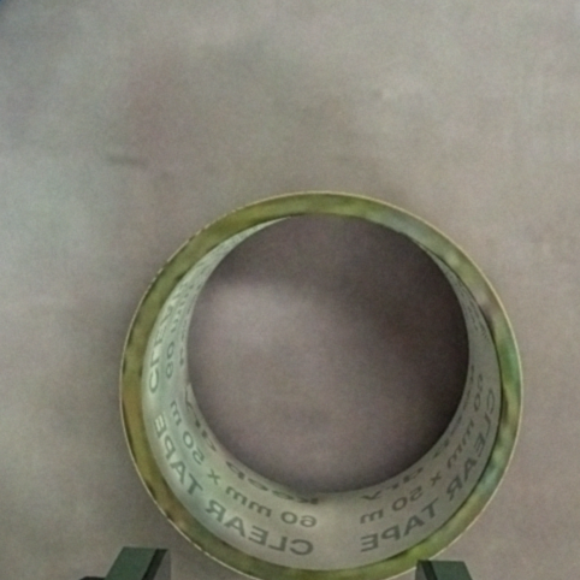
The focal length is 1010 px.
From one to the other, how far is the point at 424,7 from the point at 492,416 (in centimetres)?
10.9

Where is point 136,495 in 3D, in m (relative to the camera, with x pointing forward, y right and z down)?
(0.277, -0.042, 0.056)

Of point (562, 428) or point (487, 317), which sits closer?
point (487, 317)

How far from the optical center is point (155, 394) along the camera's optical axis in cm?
22.9

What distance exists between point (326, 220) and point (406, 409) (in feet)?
0.18

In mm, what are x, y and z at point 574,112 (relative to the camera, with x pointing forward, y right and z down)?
(262, 73, -46)

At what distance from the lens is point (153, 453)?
216mm

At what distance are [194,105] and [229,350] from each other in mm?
65

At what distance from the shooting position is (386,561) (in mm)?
214

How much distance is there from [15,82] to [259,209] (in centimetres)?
9.7

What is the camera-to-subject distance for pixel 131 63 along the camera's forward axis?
26.8 centimetres

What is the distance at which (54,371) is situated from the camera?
0.28 metres

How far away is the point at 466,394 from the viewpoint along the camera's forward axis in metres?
0.26

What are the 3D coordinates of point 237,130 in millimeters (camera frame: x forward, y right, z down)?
(268, -14, -42)

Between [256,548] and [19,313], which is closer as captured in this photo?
[256,548]

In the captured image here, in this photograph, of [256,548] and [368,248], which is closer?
[256,548]

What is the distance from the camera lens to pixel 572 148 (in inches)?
10.35

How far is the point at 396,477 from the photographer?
0.888 feet

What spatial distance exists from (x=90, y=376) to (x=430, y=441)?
9.3 cm

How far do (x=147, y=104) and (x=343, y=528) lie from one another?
0.12 metres

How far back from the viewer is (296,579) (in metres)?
0.21
